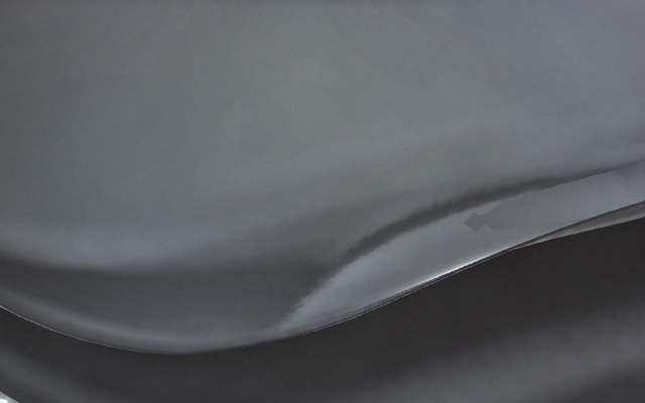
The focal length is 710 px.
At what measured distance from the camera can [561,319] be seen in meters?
0.165

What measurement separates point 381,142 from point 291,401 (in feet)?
0.203

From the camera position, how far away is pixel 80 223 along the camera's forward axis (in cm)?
17.1

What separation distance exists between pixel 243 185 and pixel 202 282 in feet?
0.081

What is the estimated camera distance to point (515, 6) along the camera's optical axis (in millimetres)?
184

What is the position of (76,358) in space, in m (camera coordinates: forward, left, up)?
(0.176, 0.061, -0.039)

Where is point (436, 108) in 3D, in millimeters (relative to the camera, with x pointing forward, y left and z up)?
(166, -27, 22)

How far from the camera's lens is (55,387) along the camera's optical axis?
17.5 centimetres

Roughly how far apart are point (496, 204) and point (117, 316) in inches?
3.42

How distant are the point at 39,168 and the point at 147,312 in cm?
5.0

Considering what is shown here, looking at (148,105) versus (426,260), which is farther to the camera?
(148,105)

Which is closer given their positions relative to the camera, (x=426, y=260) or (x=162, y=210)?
(x=426, y=260)

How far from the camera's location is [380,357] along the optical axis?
160 millimetres

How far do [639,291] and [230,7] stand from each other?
0.404ft

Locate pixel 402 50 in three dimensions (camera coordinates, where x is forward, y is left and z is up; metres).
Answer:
(0.174, -0.020, 0.037)

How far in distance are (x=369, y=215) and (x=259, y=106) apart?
0.040 m

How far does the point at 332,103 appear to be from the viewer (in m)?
0.171

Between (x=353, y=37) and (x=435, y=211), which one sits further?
(x=353, y=37)

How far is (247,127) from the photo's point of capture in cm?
17.2

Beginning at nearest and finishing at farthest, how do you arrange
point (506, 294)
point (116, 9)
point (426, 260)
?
point (426, 260)
point (506, 294)
point (116, 9)

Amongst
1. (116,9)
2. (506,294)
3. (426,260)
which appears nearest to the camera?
(426,260)

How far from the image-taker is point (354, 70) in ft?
0.568

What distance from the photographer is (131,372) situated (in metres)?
0.172
